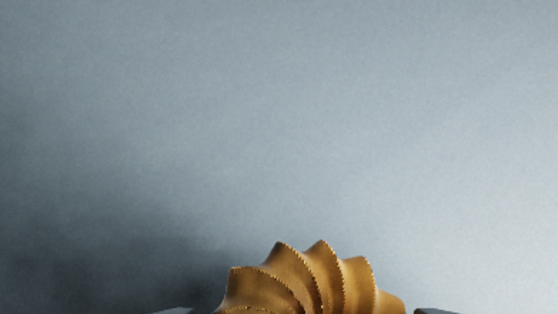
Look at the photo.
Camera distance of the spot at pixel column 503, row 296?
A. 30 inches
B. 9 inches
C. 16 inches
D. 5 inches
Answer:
D.
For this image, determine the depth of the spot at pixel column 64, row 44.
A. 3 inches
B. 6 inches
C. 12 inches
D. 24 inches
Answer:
B.
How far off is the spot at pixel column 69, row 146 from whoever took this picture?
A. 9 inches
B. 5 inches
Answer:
B.
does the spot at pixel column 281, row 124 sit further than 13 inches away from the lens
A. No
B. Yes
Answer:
A.
